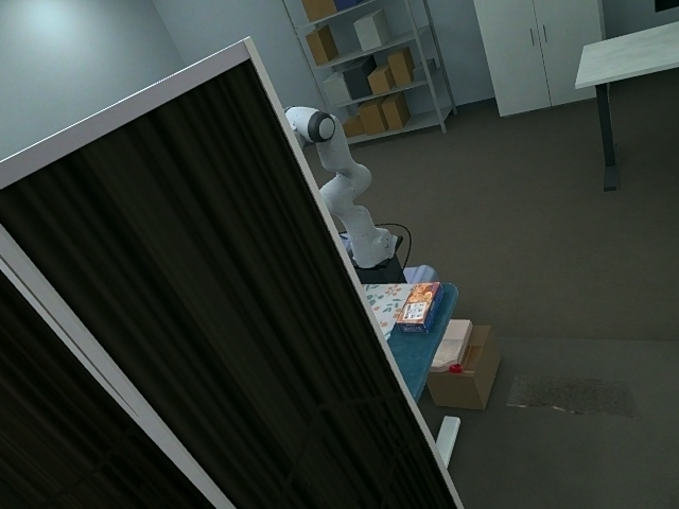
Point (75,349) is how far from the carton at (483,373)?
161.0 cm

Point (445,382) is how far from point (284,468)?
124.6 cm

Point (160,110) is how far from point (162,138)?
4.2 cm

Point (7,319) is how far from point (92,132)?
70.4 cm

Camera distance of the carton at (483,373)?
219.1 cm

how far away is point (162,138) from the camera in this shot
80.3 cm

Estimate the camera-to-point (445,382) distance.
218.2 cm

